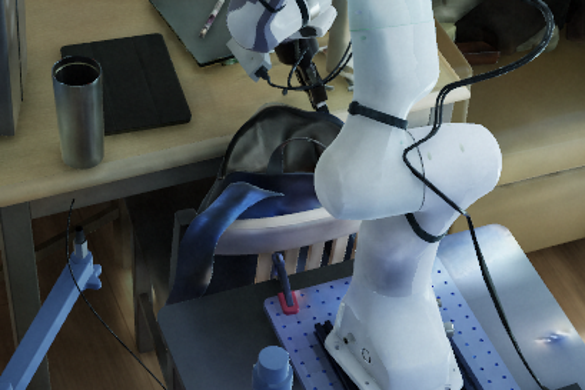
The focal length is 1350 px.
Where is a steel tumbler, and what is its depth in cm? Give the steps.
Pixel: (85, 150)
Edges: (75, 55), (82, 169)
Apparent span = sqrt((82 - 75)^2 + (169 - 55)^2) = 114 px
True span ≈ 19.8 cm
Distance = focal length * true span / apparent span = 1350 * 19.8 / 114 = 234.5 cm
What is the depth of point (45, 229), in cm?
324.9
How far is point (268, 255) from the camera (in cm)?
222.5
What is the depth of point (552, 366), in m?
2.096
